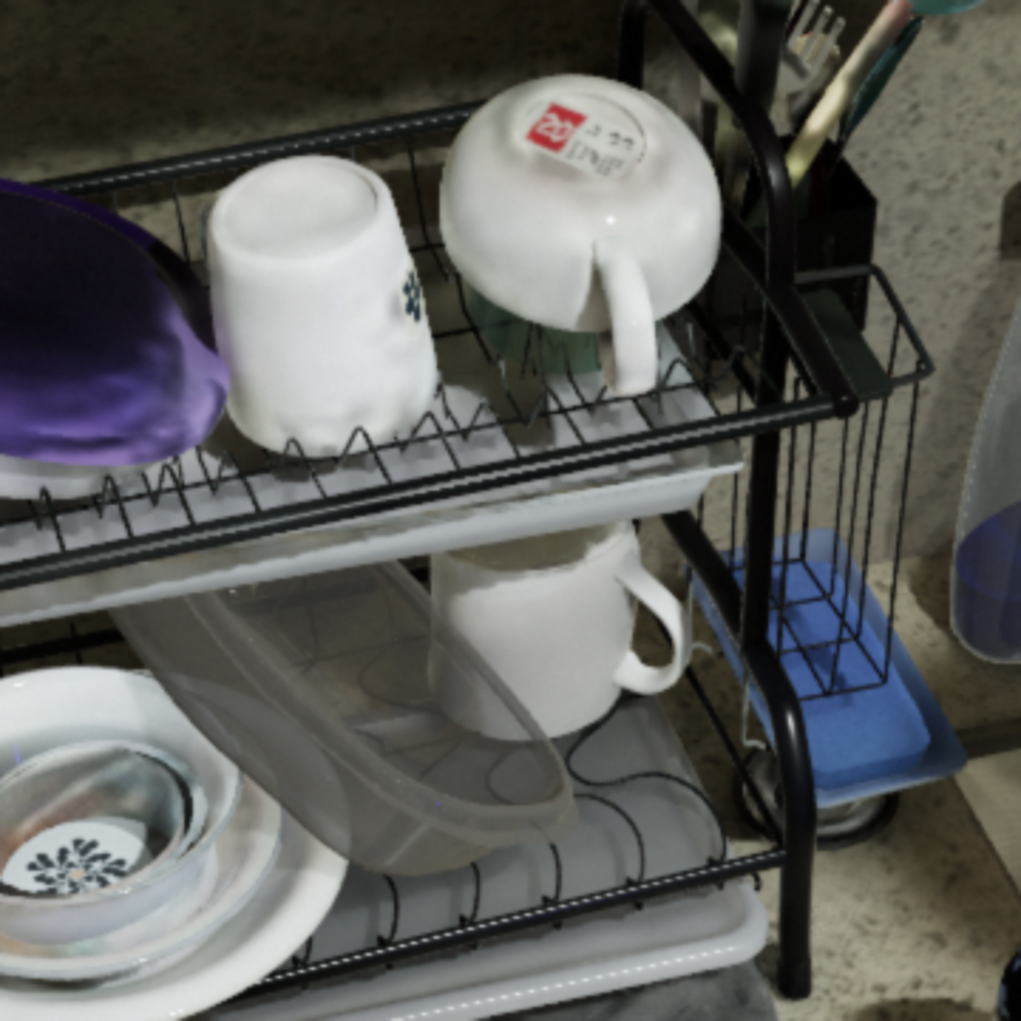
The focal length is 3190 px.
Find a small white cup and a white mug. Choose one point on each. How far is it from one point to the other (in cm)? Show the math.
Small white cup: at (347, 285), depth ≈ 120.9 cm
White mug: at (531, 168), depth ≈ 122.5 cm
Offset across the image ≈ 8.4 cm
Depth offset = 122.5 − 120.9 = 1.6 cm
Distance = √(offset across the image² + depth offset²) = √(8.4² + 1.6²) = 8.6 cm
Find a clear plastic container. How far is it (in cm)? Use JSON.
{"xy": [265, 682], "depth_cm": 129.3}
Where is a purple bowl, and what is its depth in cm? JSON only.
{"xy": [46, 302], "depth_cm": 123.4}
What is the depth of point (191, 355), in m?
1.25
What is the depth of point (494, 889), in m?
1.43
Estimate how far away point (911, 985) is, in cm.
142.7
